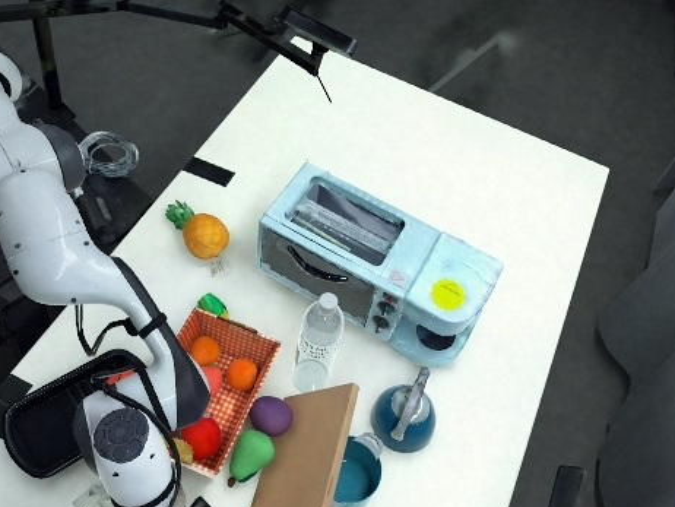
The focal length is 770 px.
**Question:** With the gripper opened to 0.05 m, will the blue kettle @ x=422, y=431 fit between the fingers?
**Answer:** No.

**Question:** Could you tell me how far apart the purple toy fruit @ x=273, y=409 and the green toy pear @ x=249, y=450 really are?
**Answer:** It comes to 0.08 m.

